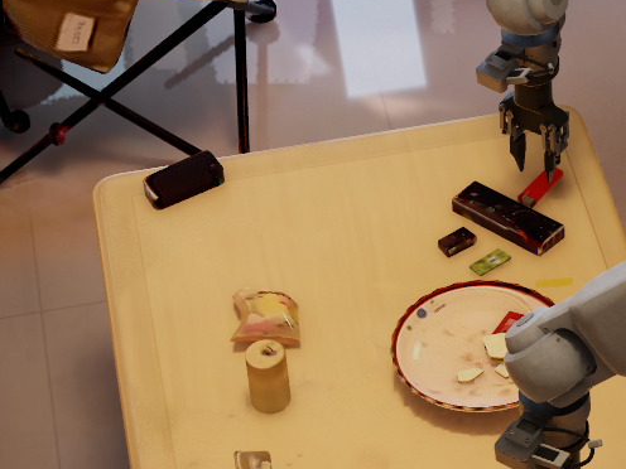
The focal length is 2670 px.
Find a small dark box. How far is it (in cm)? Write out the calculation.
Position in the image: (453, 243)
Edge pixels: (441, 250), (472, 233)
Size in pixels = √((472 - 441)² + (250 - 233)²) = 35 px
Physical size ≈ 4.9 cm
Depth = focal length · physical size / size in pixels = 2670 · 4.9 / 35 = 373.8 cm
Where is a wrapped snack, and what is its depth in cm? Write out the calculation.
Position in the image: (271, 315)
Edge pixels: (241, 314), (297, 318)
Size in pixels = √((297 - 241)² + (318 - 314)²) = 56 px
Physical size ≈ 7.2 cm
Depth = focal length · physical size / size in pixels = 2670 · 7.2 / 56 = 343.3 cm
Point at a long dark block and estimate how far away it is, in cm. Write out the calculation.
Position in the image: (494, 216)
Edge pixels: (499, 235), (516, 201)
Size in pixels = √((516 - 499)² + (235 - 201)²) = 38 px
Physical size ≈ 5.3 cm
Depth = focal length · physical size / size in pixels = 2670 · 5.3 / 38 = 372.4 cm
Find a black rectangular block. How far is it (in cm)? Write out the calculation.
Position in the image: (191, 175)
Edge pixels: (145, 196), (220, 164)
Size in pixels = √((220 - 145)² + (196 - 164)²) = 82 px
Physical size ≈ 11.1 cm
Depth = focal length · physical size / size in pixels = 2670 · 11.1 / 82 = 361.4 cm
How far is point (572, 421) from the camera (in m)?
2.775
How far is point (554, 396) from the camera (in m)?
2.728
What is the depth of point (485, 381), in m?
3.308
